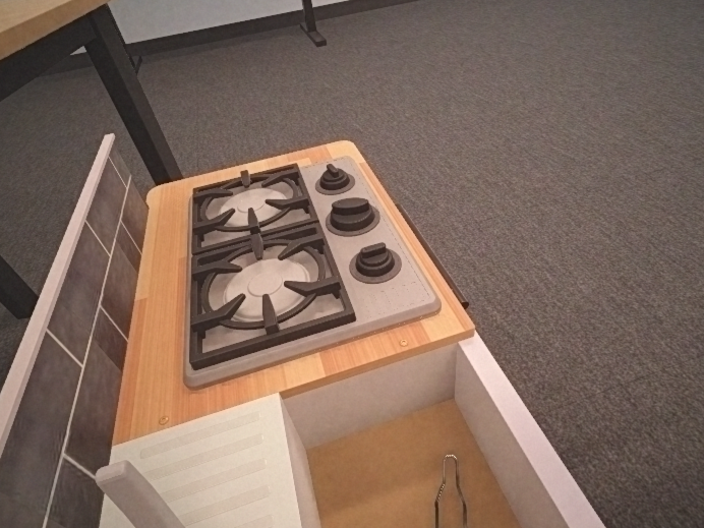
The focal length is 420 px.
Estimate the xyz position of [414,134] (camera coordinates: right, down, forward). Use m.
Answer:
(0.261, -0.539, 1.759)

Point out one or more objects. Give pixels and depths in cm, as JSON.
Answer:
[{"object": "knob", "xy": [335, 174], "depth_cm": 48.5}]

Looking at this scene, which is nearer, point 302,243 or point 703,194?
point 302,243

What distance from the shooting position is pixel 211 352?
32.7 cm

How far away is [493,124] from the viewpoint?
1.734 metres

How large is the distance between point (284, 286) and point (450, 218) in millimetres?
1023

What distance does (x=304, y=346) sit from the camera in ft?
1.097

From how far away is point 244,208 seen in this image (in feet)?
1.567

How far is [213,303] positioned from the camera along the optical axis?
38.1cm

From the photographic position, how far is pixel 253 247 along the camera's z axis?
0.403 m

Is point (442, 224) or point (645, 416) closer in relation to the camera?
point (645, 416)

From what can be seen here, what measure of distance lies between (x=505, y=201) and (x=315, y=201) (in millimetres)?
1006

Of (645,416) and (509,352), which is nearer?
(645,416)

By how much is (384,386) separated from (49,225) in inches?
67.20

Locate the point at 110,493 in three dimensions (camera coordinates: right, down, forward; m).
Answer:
(-0.093, 0.089, 0.166)

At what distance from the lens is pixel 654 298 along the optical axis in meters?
0.972

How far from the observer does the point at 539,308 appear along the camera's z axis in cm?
99.7

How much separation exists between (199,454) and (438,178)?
1.334m
